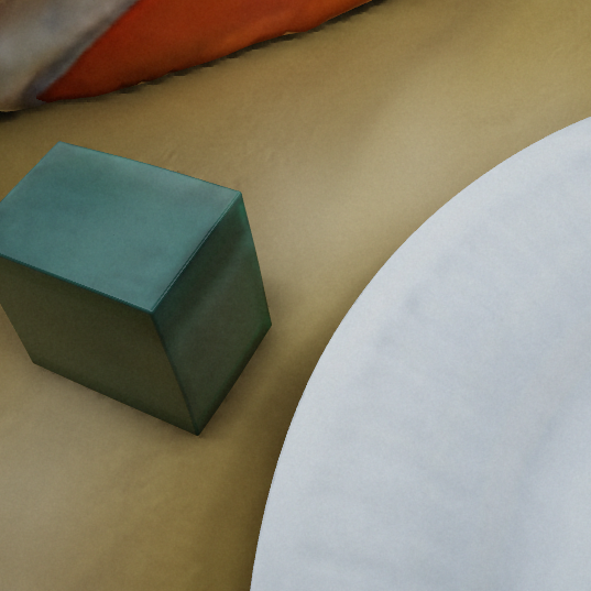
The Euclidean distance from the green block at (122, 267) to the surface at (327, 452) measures four centimetres.
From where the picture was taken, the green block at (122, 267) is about thirteen centimetres away.
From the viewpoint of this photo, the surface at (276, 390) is sixteen centimetres away.
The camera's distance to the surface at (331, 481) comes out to thirteen centimetres.
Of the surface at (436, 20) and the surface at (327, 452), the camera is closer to the surface at (327, 452).
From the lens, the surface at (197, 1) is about twenty-two centimetres away.
